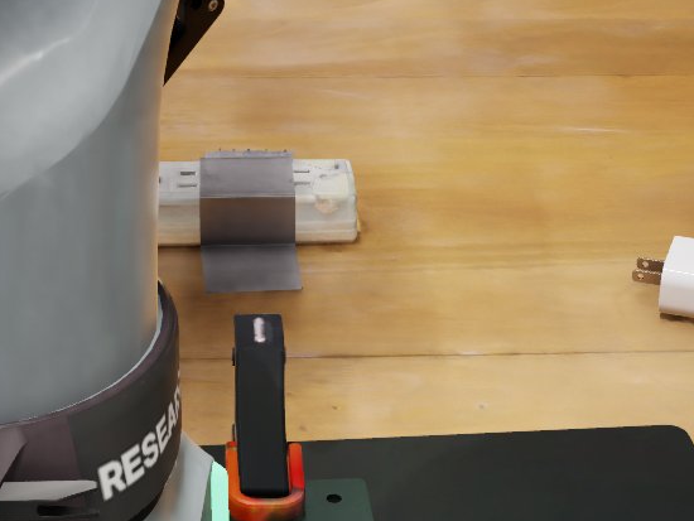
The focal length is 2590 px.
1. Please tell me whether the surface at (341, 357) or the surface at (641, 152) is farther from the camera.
surface at (641, 152)
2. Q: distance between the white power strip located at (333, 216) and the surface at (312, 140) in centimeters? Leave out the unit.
12
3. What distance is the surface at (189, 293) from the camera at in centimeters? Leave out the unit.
125
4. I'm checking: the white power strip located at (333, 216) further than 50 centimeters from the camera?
yes
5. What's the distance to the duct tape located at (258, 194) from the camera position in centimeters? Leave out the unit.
128
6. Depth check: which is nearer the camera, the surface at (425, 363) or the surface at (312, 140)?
surface at (425, 363)
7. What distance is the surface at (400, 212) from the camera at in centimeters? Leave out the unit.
133
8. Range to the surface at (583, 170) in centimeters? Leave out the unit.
138
